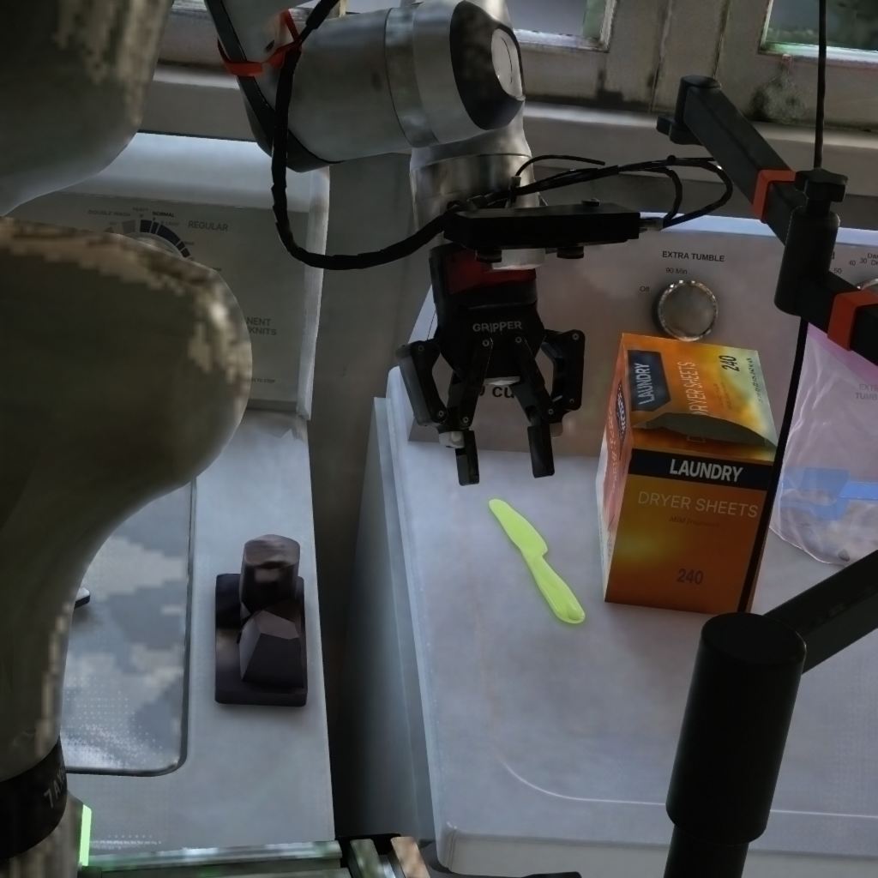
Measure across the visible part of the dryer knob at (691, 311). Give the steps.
Real span ≈ 5.1 cm
Endpoints: (651, 311), (717, 311)
Apparent span = 717 - 651 = 66 px
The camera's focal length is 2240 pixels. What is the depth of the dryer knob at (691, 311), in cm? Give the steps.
Depth = focal length * real span / apparent span = 2240 * 5.1 / 66 = 173.1 cm
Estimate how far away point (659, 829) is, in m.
1.321
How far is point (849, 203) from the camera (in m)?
2.035
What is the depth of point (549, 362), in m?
1.751
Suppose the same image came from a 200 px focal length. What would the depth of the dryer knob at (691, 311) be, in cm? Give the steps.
Depth = focal length * real span / apparent span = 200 * 5.1 / 66 = 15.5 cm
